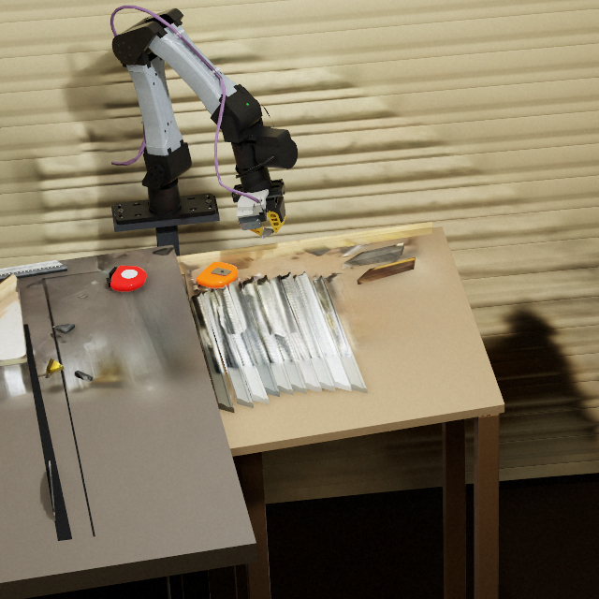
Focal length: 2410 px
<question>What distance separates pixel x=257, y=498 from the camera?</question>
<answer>14.3 ft</answer>
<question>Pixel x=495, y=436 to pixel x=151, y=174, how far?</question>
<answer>2.9 ft</answer>
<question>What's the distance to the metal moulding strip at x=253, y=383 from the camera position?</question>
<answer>14.4 ft</answer>
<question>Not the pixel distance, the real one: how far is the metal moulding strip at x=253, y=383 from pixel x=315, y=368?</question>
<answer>0.4 ft</answer>
